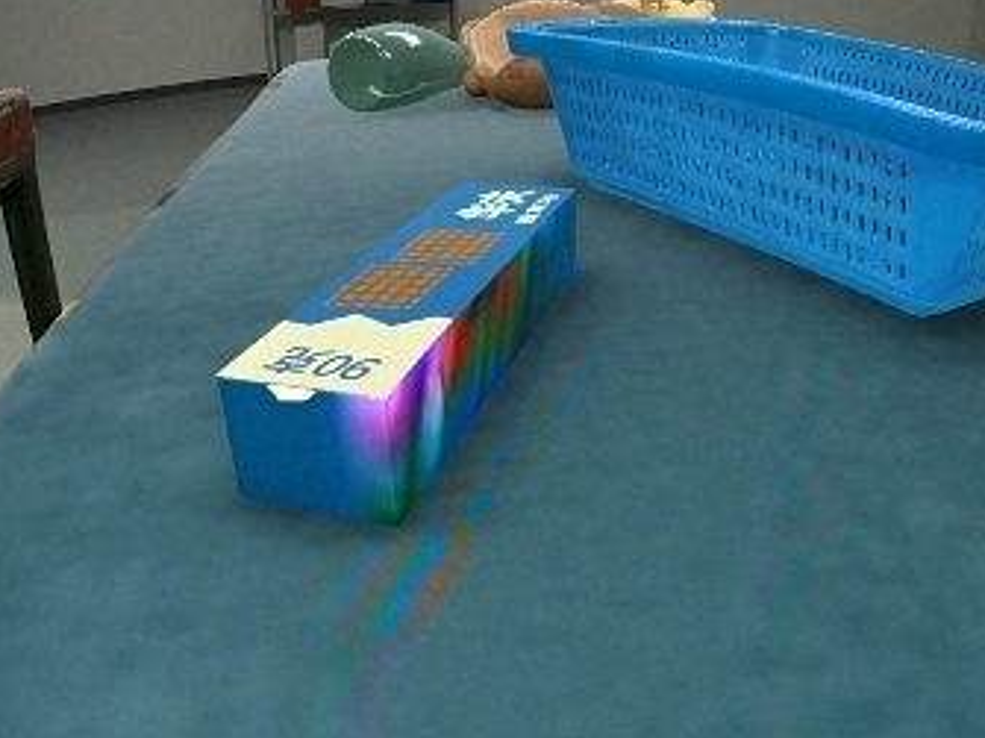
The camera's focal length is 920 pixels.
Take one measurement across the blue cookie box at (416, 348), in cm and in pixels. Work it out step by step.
Actual size ≈ 6.7 cm
Edge pixels: (326, 286), (487, 397)
Apparent size = √((487 − 326)² + (397 − 286)²) = 196 px
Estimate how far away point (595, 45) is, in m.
0.44
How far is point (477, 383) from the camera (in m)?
0.31
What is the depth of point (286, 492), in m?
0.27
